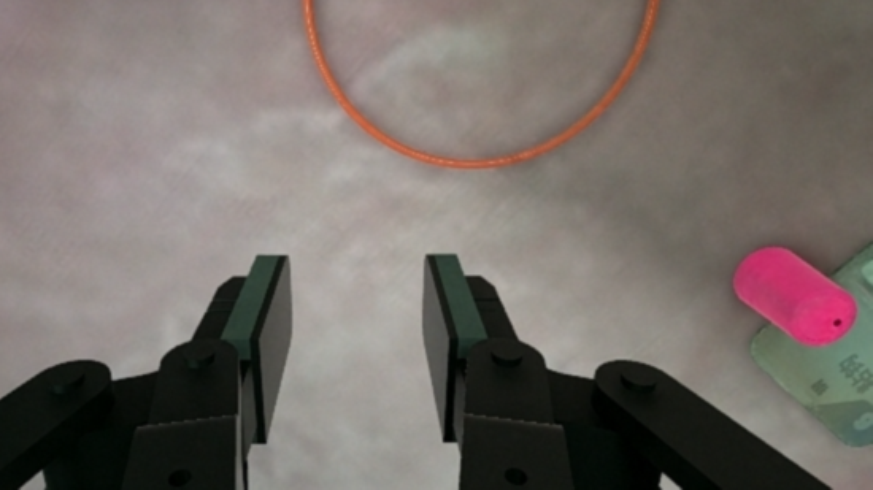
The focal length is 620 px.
Query: What left/right and up/down correction puts the pink cylinder at pixel 811,321 dead ahead of the jaws? Answer in cm. Return JSON. Positive means right and down.
Result: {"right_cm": 19.0, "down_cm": 6.7}
Query: Which way should the end effector shift to line up with the orange ring at pixel 310,29, left or right? Return JSON.
Result: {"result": "left"}
Query: Please estimate the fingertips' distance from the spot at pixel 762,275. Answer in cm. Return JSON.
Result: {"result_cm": 23.0}
Query: How far left or right, up or down, and forward or back must the fingertips move to reach the spot at pixel 775,351? Answer in cm. Return JSON. Count right and down and forward as positive.
Result: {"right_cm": 20.6, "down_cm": 10.6, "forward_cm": 14.1}
Query: Is the pink cylinder at pixel 811,321 still farther away than 20 centimeters along the line the tool tip is pointing? Return JSON.
Result: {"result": false}
